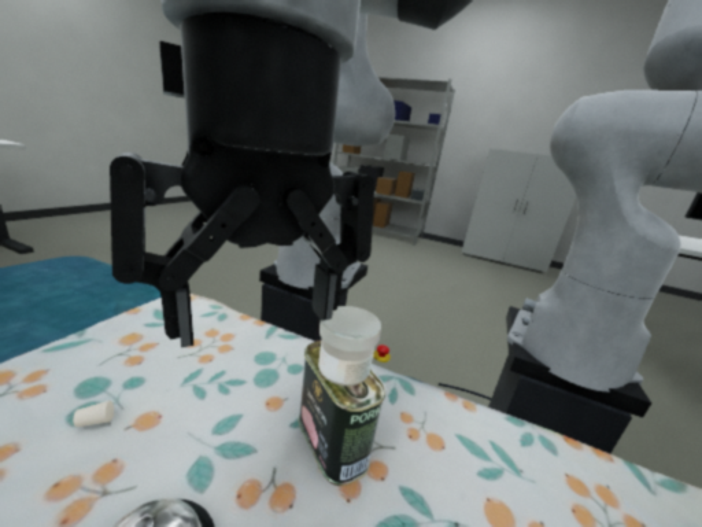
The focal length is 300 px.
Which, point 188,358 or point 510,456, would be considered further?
point 188,358

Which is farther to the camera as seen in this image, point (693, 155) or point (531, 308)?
point (531, 308)

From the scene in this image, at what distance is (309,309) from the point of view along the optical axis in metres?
0.605

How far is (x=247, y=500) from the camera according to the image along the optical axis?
257 millimetres

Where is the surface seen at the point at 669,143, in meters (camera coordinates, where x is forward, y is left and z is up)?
(0.343, -0.361, 0.136)

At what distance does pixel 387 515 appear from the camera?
260 mm

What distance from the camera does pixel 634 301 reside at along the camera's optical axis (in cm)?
39.5

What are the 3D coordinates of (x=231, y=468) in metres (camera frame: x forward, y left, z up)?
(0.279, 0.111, -0.189)

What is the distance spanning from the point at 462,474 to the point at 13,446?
1.380 ft

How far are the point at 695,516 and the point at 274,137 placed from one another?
0.505 meters

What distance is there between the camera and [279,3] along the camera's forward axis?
111 mm

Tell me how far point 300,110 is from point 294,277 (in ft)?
1.608

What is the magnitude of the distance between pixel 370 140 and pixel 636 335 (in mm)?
500

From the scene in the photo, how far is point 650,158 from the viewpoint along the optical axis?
0.357 m

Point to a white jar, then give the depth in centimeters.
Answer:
(350, 368), 25.9 centimeters

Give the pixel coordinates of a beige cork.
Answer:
(80, 416)

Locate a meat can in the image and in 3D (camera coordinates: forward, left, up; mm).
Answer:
(336,445), at (264, 13, -159)

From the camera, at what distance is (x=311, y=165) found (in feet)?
0.564

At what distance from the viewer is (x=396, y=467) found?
30.2 cm

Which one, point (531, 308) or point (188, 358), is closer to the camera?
point (188, 358)
